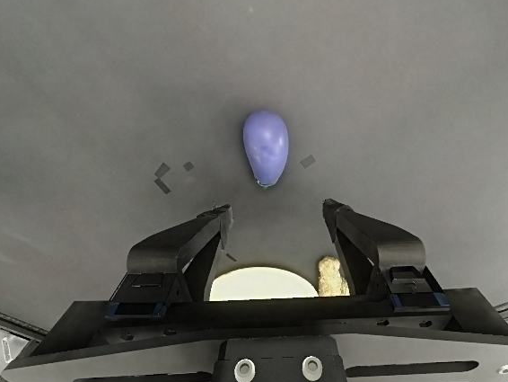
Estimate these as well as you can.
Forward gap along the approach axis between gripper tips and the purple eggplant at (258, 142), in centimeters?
5.0 cm

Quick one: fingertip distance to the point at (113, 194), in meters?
0.202 m

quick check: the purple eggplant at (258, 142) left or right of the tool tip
left

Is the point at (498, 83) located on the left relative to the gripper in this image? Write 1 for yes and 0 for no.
0

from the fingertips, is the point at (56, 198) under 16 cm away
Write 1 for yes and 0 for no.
0

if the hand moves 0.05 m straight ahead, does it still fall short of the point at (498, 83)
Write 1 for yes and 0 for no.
1

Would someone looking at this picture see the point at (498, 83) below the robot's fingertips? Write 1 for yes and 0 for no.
0

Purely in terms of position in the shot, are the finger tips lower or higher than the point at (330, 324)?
higher

